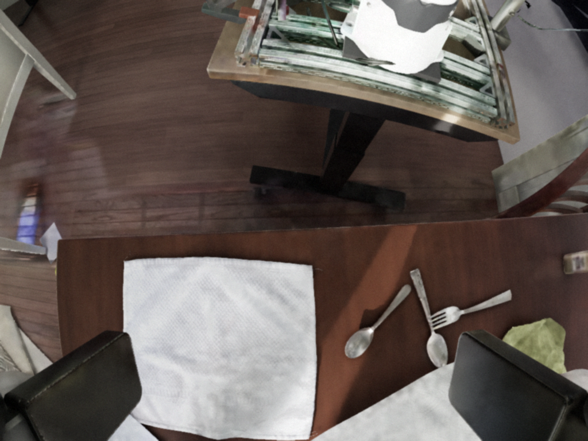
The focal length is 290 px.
What is the depth value of the paper note at (53, 232)? In centimeters, please. Roughly is fine.
Answer:
About 113 cm.
How far is the white cloth napkin at (229, 349) from me, looking through this camera? In centimeters, please. Roughly is fine.
Answer:
About 37 cm.
depth of the fork at (452, 312)
In centimeters, please. Roughly is fine.
Answer:
About 39 cm.
camera to the point at (285, 116) distance pls
In centimeters, please. Roughly is fine.
Answer:
About 128 cm.
How much distance separates the camera from the point at (249, 197)? In centimeters, please. Roughly is fine.
Answer:
About 120 cm.
